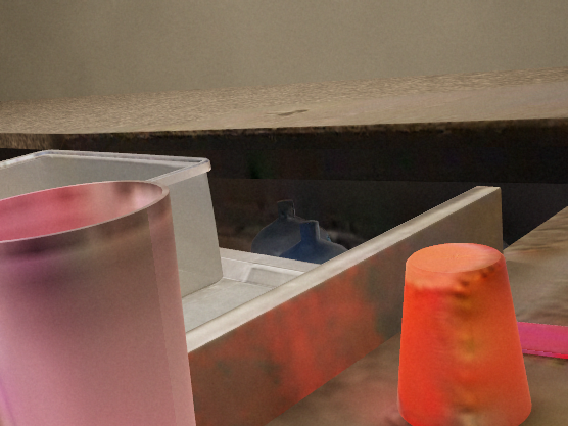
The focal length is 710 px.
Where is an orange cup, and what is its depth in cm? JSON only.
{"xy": [467, 375], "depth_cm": 34.7}
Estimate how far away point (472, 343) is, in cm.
34.4
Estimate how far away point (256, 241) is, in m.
2.28
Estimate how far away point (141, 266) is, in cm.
20.5
